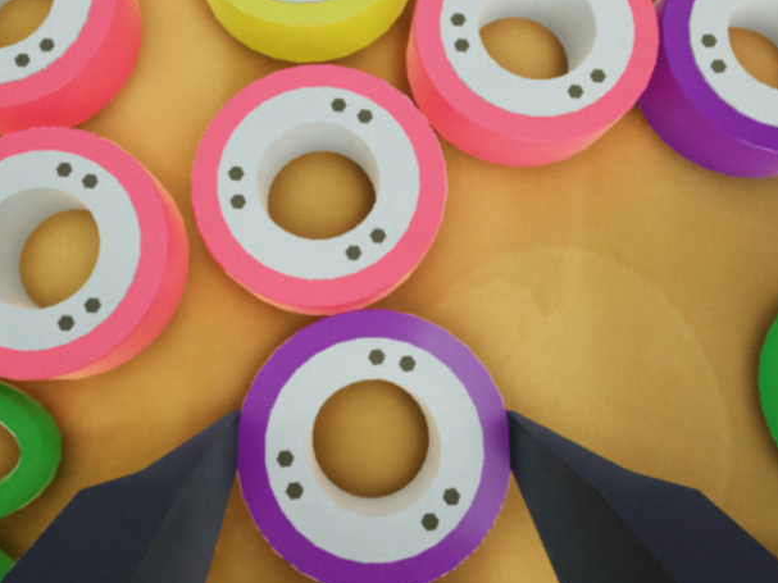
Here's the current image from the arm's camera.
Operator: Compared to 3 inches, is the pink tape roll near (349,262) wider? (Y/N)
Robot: N
